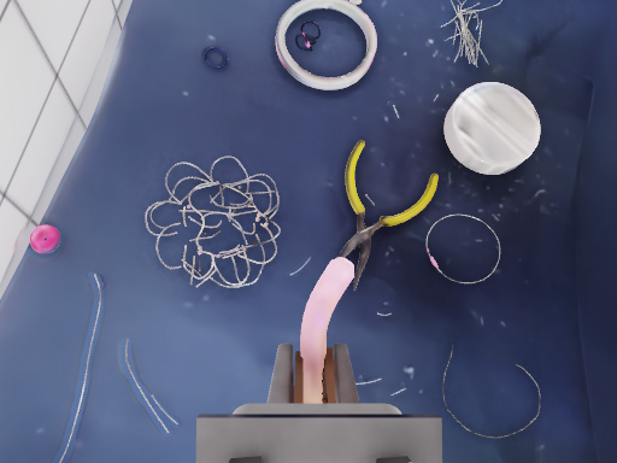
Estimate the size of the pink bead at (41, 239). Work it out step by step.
Physical size ≈ 2.2 cm
Endpoints: (30, 239), (59, 239)
Size in pixels = 59 - 30 = 29 px
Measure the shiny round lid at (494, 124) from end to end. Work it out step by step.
Physical size ≈ 8.1 cm
Endpoints: (459, 160), (524, 95)
Size in pixels = sqrt((524 - 459)^2 + (160 - 95)^2) = 92 px
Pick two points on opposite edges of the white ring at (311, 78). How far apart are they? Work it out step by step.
Physical size ≈ 9.1 cm
Endpoints: (276, 45), (377, 45)
Size in pixels = 377 - 276 = 101 px
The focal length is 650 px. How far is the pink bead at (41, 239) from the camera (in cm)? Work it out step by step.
Distance = focal length * physical size / size in pixels = 650 * 2.2 / 29 = 49.3 cm
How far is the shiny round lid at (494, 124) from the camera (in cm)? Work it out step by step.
Distance = focal length * physical size / size in pixels = 650 * 8.1 / 92 = 57.2 cm
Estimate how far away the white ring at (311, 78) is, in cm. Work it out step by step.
Distance = focal length * physical size / size in pixels = 650 * 9.1 / 101 = 58.6 cm
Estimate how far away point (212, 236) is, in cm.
52.7
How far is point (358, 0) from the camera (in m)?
0.598
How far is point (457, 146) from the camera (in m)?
0.550
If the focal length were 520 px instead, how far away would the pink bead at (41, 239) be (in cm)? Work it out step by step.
Distance = focal length * physical size / size in pixels = 520 * 2.2 / 29 = 39.4 cm
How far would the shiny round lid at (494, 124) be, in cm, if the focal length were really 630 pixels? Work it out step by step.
Distance = focal length * physical size / size in pixels = 630 * 8.1 / 92 = 55.5 cm
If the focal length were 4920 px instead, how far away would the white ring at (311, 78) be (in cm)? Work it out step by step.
Distance = focal length * physical size / size in pixels = 4920 * 9.1 / 101 = 443.3 cm
